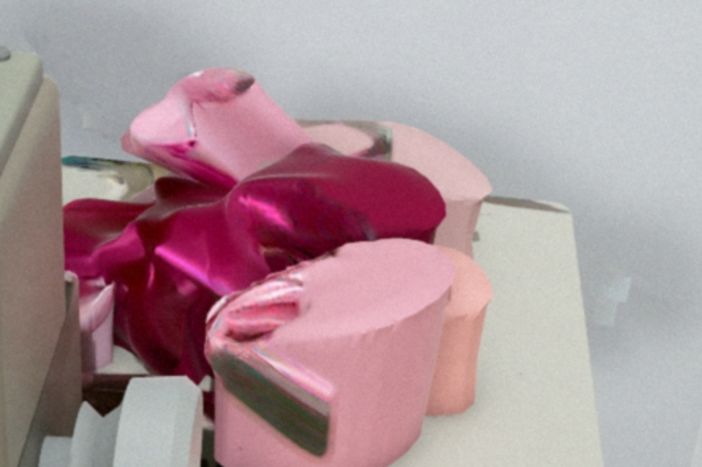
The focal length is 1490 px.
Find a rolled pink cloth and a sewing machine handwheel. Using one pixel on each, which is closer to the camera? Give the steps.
Rolled pink cloth: at (308, 401), depth ≈ 63.4 cm
Sewing machine handwheel: at (147, 439), depth ≈ 53.4 cm
Comparison: 53.4 < 63.4
Closer to the camera: sewing machine handwheel
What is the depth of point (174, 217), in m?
0.700
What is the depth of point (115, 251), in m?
0.711
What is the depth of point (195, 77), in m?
0.748
